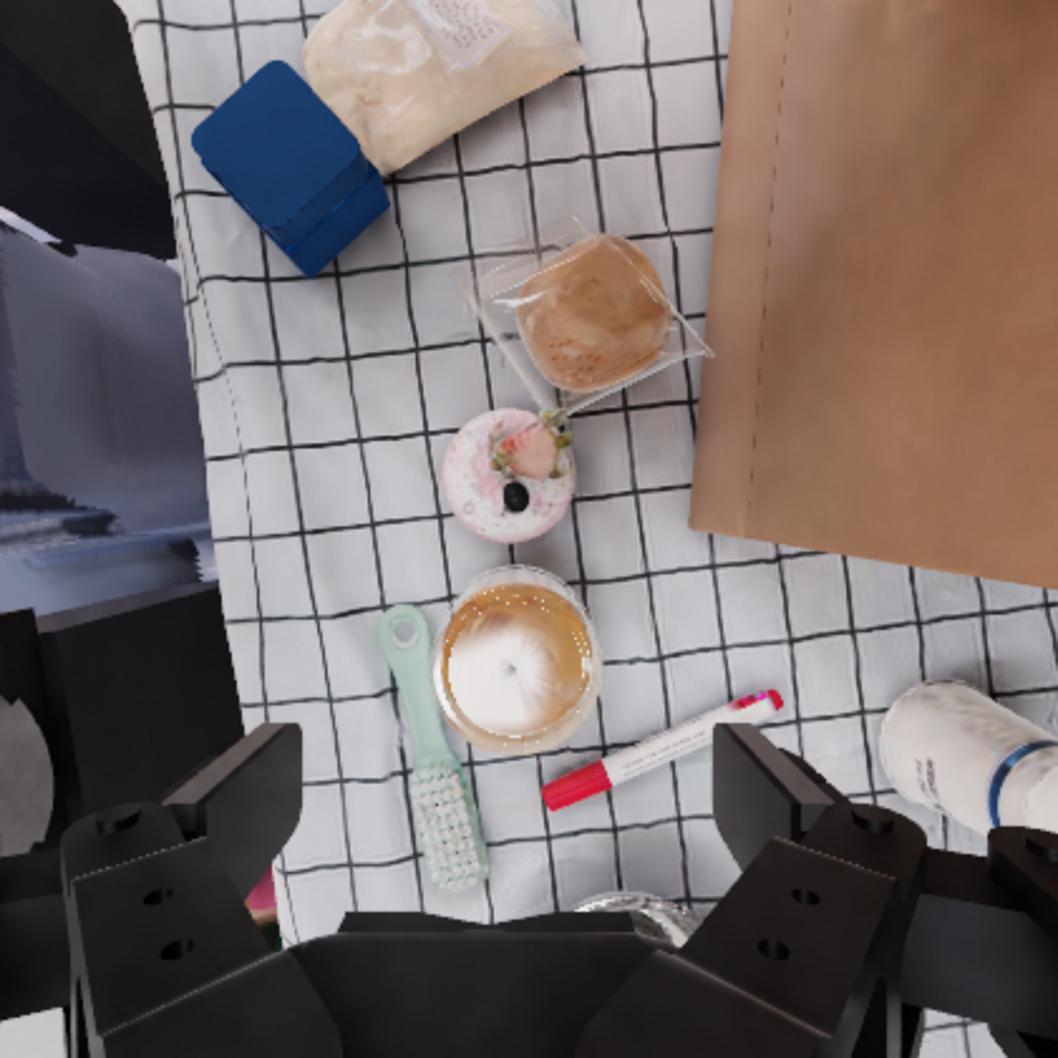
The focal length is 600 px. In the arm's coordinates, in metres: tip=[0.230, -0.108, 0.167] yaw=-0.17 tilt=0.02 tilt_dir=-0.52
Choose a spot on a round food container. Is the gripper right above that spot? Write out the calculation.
Round food container: pixel (530, 631)
Spot straight below the gripper: (514, 623)
Offset right in the image ≈ 0.008 m
Offset up in the image ≈ -0.004 m
Image right, in the arm's axes = (cos(yaw), sin(yaw)) = (cos(-0.17), sin(-0.17)) = (0.986, -0.169)
Image up, in the arm's axes = (-sin(yaw), cos(yaw)) = (0.169, 0.986)
Move = offset right × image right + offset up × image up = 0.008 × (0.986, -0.169) + (-0.004) × (0.169, 0.986) = (0.007, -0.005) m
Goal = tip + move = (0.230, -0.108) + (0.007, -0.005) = (0.237, -0.113) m
Distance to move = √(0.007² + (-0.005)²) = 0.009 m
Lined up (within 0.02 m)? 0.009 < 0.02, so yes
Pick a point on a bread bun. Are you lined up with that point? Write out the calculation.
Bread bun: pixel (593, 298)
Spot straight below the gripper: (514, 623)
Offset right in the image ≈ 0.039 m
Offset up in the image ≈ 0.156 m
Image right, in the arm's axes = (cos(yaw), sin(yaw)) = (cos(-0.17), sin(-0.17)) = (0.986, -0.169)
Image up, in the arm's axes = (-sin(yaw), cos(yaw)) = (0.169, 0.986)
Move = offset right × image right + offset up × image up = 0.039 × (0.986, -0.169) + 0.156 × (0.169, 0.986) = (0.065, 0.147) m
Goal = tip + move = (0.230, -0.108) + (0.065, 0.147) = (0.295, 0.039) m
Distance to move = √(0.065² + 0.147²) = 0.161 m
Lined up (within 0.02 m)? 0.161 ≥ 0.02, so no
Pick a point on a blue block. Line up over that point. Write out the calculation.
Blue block: pixel (288, 180)
Spot straight below the gripper: (514, 623)
Offset right in the image ≈ -0.106 m
Offset up in the image ≈ 0.208 m
Image right, in the arm's axes = (cos(yaw), sin(yaw)) = (cos(-0.17), sin(-0.17)) = (0.986, -0.169)
Image up, in the arm's axes = (-sin(yaw), cos(yaw)) = (0.169, 0.986)
Move = offset right × image right + offset up × image up = -0.106 × (0.986, -0.169) + 0.208 × (0.169, 0.986) = (-0.069, 0.223) m
Goal = tip + move = (0.230, -0.108) + (-0.069, 0.223) = (0.161, 0.115) m
Distance to move = √((-0.069)² + 0.223²) = 0.233 m
Already lined up (within 0.02 m)? 0.233 ≥ 0.02, so no
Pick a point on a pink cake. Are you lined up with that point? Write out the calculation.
Pink cake: pixel (494, 494)
Spot straight below the gripper: (514, 623)
Offset right in the image ≈ -0.009 m
Offset up in the image ≈ 0.060 m
Image right, in the arm's axes = (cos(yaw), sin(yaw)) = (cos(-0.17), sin(-0.17)) = (0.986, -0.169)
Image up, in the arm's axes = (-sin(yaw), cos(yaw)) = (0.169, 0.986)
Move = offset right × image right + offset up × image up = -0.009 × (0.986, -0.169) + 0.060 × (0.169, 0.986) = (0.001, 0.061) m
Goal = tip + move = (0.230, -0.108) + (0.001, 0.061) = (0.231, -0.047) m
Distance to move = √(0.001² + 0.061²) = 0.061 m
Lined up (within 0.02 m)? 0.061 ≥ 0.02, so no
